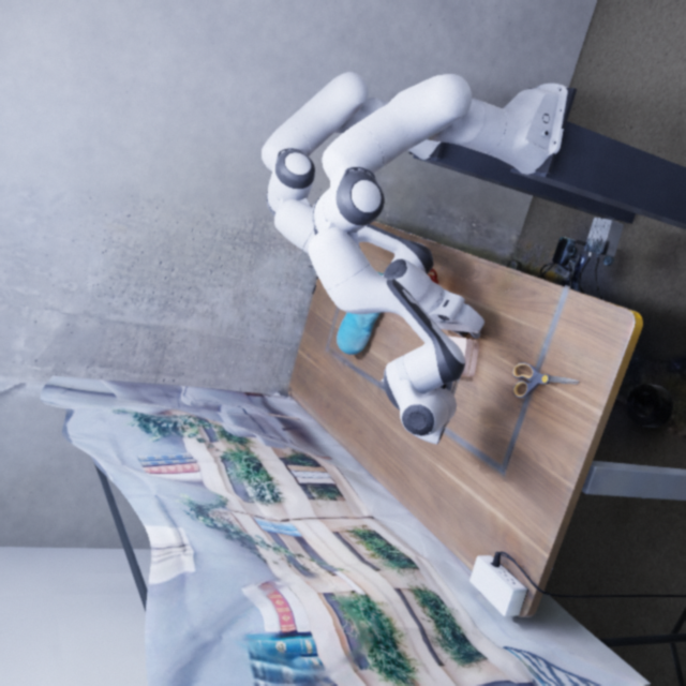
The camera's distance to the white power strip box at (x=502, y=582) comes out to 1.70 m.
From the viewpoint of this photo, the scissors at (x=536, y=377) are 1.75 m away.
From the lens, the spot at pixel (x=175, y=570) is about 1.46 m away.
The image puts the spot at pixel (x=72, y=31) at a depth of 2.27 m.
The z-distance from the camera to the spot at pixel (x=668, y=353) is 2.48 m.
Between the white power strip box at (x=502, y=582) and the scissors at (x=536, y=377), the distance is 0.47 m.
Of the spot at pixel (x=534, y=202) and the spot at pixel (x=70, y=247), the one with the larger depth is the spot at pixel (x=534, y=202).
